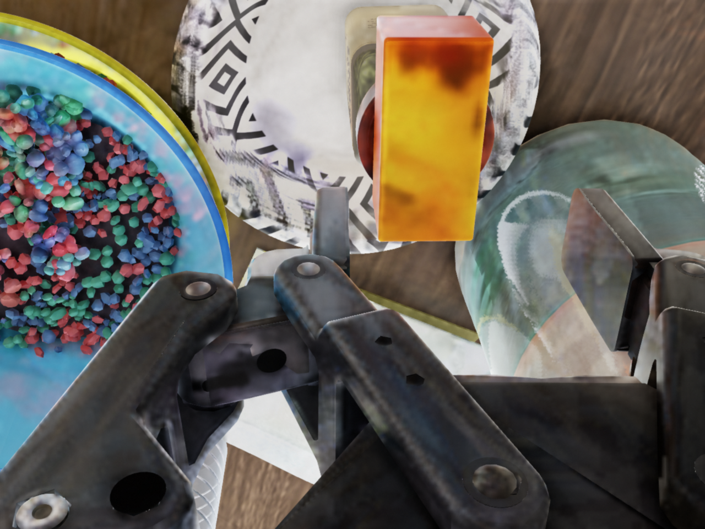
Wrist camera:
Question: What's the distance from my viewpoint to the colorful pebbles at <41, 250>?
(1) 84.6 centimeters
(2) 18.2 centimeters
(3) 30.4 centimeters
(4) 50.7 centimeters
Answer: 3

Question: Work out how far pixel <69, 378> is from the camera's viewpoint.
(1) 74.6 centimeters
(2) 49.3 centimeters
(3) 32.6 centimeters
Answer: 3

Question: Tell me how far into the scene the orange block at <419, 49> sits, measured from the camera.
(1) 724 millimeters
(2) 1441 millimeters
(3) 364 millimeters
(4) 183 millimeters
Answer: 4

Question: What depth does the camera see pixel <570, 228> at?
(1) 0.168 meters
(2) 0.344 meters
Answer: 1

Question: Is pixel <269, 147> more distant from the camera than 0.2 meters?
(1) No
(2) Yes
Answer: 2

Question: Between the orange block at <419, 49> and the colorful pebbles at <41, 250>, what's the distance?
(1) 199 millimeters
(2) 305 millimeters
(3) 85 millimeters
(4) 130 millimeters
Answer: 1

